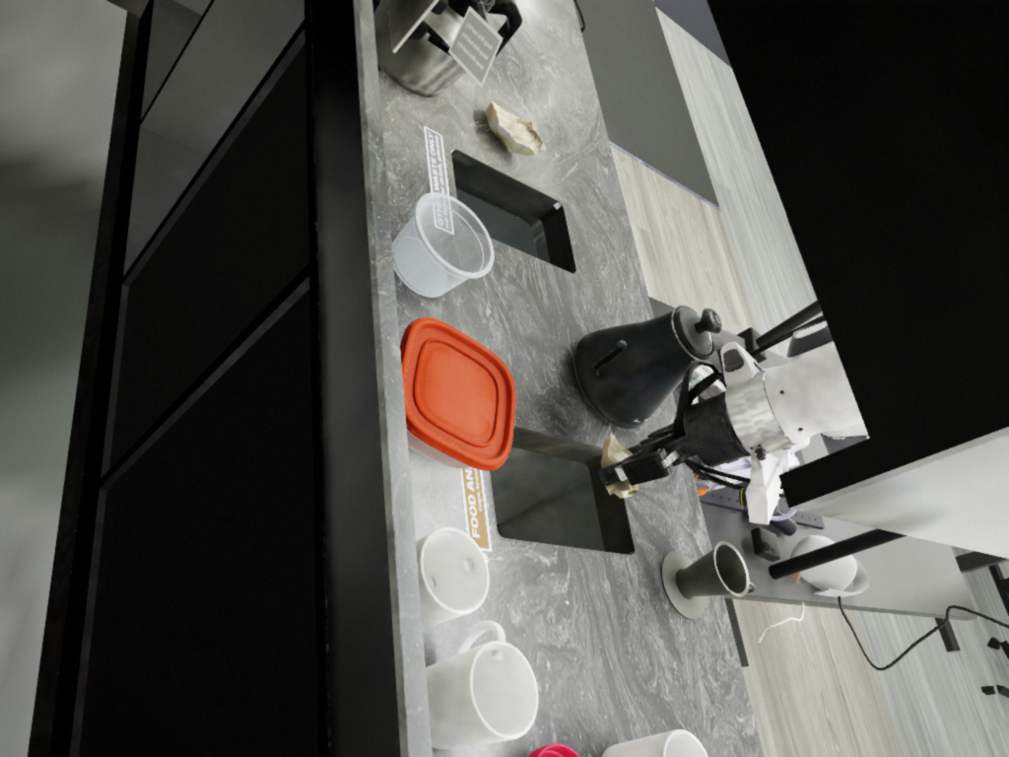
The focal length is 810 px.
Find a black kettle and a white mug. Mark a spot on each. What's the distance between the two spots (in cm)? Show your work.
Black kettle: at (631, 362), depth ≈ 107.9 cm
White mug: at (484, 702), depth ≈ 75.4 cm
Offset across the image ≈ 37.5 cm
Depth offset = 107.9 - 75.4 = 32.5 cm
Total distance = √(offset across the image² + depth offset²) = √(37.5² + 32.5²) = 49.6 cm
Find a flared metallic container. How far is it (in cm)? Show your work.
Location: (725, 577)
Edge pixels: (666, 593), (741, 557)
Apparent span = √((741 - 666)² + (593 - 557)²) = 83 px
Real span ≈ 11.1 cm
Distance from the camera = focal length · real span / apparent span = 810 · 11.1 / 83 = 108.3 cm
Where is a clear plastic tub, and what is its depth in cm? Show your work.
Location: (430, 239)
Edge pixels: (405, 284), (474, 214)
Apparent span = √((474 - 405)² + (284 - 214)²) = 98 px
Real span ≈ 12.6 cm
Distance from the camera = focal length · real span / apparent span = 810 · 12.6 / 98 = 104.1 cm
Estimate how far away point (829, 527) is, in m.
1.727
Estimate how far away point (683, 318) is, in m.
1.053
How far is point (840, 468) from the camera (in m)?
0.391
